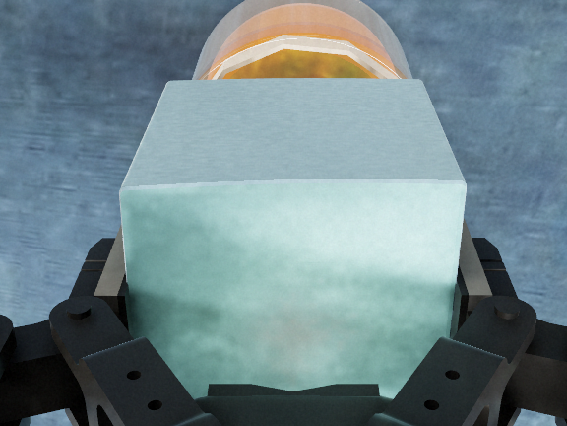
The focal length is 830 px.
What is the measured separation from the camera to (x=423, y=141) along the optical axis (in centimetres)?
18.7

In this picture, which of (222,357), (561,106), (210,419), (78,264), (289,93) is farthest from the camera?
(78,264)

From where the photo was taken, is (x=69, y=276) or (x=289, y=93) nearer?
(x=289, y=93)

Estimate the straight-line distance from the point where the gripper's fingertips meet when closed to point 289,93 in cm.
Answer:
4.0

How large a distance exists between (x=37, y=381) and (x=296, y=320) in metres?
0.055

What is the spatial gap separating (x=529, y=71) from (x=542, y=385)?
0.180m

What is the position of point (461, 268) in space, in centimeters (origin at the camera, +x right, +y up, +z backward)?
(3.9, -1.2, -18.4)

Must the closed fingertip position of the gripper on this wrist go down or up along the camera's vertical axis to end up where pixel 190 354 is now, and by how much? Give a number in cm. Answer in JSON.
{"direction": "down", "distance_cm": 2.3}

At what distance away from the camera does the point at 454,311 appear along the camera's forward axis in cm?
18.3

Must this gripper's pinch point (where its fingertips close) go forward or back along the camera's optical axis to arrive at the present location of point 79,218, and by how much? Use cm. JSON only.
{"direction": "forward", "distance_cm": 13.8}

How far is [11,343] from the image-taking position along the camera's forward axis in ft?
0.535

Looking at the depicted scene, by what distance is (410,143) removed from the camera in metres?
0.186

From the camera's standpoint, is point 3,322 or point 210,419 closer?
point 210,419

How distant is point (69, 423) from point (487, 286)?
0.944 ft

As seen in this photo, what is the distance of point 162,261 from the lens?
0.176m

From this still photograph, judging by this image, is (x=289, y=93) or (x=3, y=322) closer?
(x=3, y=322)

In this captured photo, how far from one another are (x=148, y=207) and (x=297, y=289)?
1.44 inches

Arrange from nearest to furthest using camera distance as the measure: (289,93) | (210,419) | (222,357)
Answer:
1. (210,419)
2. (222,357)
3. (289,93)

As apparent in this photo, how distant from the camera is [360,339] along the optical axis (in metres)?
0.185

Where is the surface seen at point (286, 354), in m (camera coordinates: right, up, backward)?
(0.001, -0.032, -0.187)

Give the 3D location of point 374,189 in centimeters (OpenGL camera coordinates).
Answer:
(1.8, 0.5, -16.8)

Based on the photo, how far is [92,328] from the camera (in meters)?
0.164

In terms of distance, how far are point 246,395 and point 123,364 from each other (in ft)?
0.074

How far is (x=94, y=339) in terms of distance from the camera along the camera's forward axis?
160 mm

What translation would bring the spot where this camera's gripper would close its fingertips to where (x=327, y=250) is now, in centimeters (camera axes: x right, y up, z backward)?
(0.7, 0.1, 3.9)

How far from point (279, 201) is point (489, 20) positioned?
0.568 ft

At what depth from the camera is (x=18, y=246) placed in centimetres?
35.9
